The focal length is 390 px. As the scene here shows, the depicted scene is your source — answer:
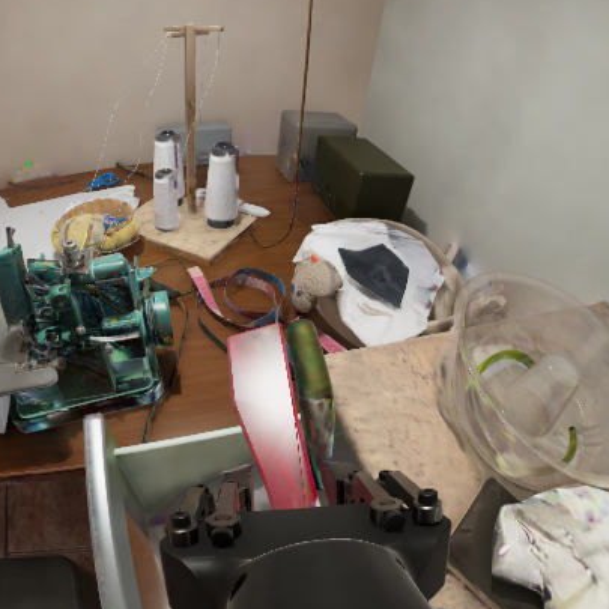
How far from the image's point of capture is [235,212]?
75.0cm

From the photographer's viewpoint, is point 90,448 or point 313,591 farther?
point 90,448

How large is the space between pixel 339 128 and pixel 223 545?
3.271ft

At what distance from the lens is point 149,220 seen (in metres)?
0.758

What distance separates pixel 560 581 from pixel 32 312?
53.7 centimetres

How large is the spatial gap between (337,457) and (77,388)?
31.9cm

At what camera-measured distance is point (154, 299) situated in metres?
0.437

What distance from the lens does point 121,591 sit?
182 mm

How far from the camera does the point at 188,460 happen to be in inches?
12.89

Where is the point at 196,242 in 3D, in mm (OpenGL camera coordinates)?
(-201, 118, -715)

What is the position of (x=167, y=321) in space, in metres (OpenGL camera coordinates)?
(-0.157, -0.017, -0.432)

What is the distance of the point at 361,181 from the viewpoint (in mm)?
755

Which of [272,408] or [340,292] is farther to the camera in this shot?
[340,292]

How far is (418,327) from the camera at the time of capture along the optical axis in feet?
1.655

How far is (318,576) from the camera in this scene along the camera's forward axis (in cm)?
6.3

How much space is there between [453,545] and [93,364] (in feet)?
1.311

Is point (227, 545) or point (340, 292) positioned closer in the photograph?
point (227, 545)
